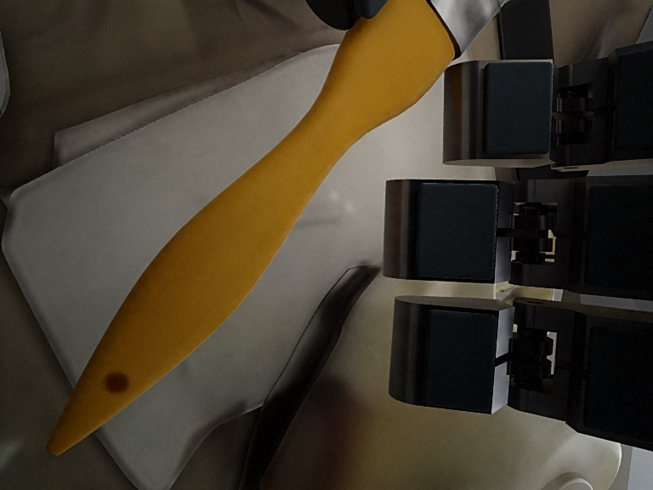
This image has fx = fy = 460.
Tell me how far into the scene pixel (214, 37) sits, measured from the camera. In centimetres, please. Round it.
19

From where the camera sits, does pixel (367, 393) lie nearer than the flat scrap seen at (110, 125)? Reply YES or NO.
NO.

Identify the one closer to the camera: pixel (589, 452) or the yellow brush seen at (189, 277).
yellow brush seen at (189, 277)

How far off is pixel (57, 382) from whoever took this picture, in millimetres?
185

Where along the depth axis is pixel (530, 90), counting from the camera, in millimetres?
110

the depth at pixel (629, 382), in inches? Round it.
4

